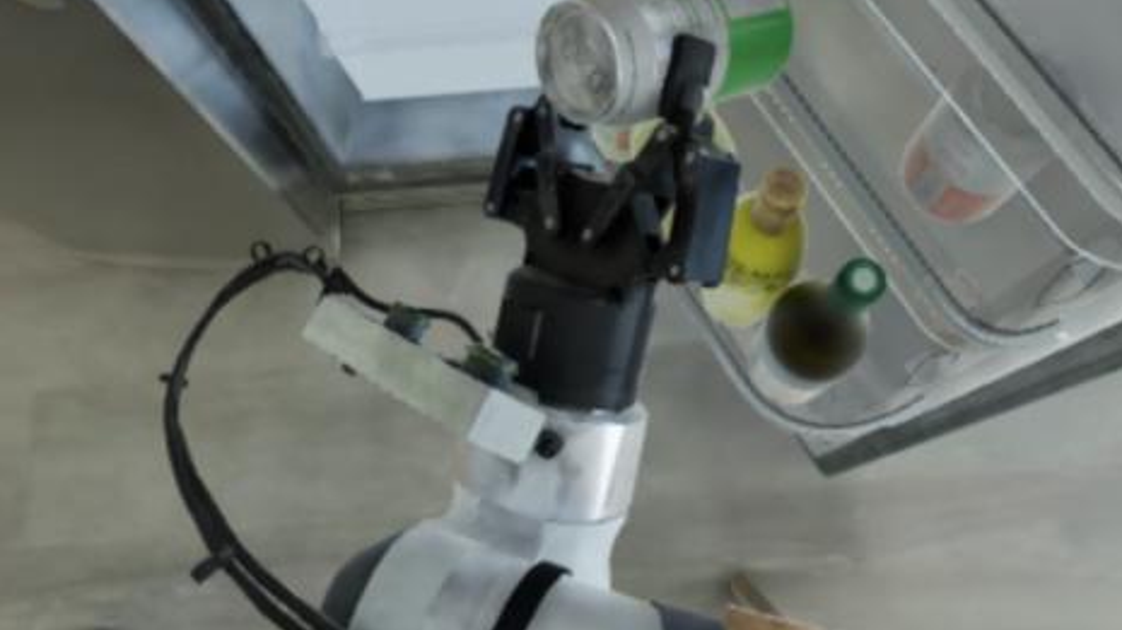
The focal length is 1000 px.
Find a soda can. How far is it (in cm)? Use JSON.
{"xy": [614, 44], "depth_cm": 41.5}
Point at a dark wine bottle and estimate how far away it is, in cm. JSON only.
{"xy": [816, 312], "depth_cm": 64.4}
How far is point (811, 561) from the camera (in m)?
1.42
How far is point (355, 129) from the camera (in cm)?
145.3
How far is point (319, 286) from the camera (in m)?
1.54
